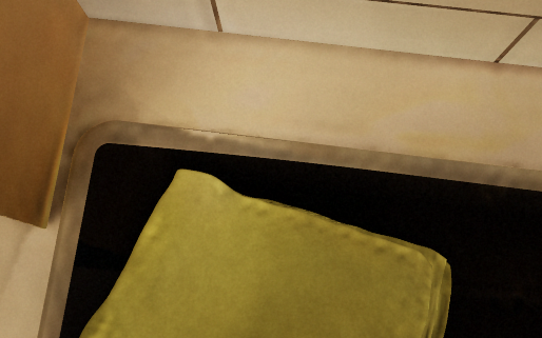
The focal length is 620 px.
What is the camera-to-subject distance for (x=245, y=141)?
0.654 feet

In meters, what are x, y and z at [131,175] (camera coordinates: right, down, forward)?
(-0.045, 0.002, 0.197)

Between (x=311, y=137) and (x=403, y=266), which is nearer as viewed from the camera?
(x=403, y=266)

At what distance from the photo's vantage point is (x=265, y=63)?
0.688 ft

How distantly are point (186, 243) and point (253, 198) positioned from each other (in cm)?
2.5

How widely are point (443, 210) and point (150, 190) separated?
9.3 cm

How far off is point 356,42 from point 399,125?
3.2 centimetres

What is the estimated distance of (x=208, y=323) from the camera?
0.591 feet

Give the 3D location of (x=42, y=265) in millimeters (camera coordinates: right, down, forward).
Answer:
(-72, 30, 196)

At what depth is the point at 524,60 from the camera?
0.205 m

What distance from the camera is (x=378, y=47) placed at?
209 millimetres

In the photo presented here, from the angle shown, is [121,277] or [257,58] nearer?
[121,277]

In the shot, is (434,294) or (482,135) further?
(482,135)

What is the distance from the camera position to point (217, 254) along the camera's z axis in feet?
0.604

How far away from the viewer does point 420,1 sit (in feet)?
0.575

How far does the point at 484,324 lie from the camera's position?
187mm

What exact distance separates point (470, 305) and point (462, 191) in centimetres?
3.6

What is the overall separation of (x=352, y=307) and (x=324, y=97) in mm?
70

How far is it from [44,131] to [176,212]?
0.048 metres

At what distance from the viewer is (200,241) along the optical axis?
0.183m

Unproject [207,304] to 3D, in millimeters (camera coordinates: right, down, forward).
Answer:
(-19, 40, 181)
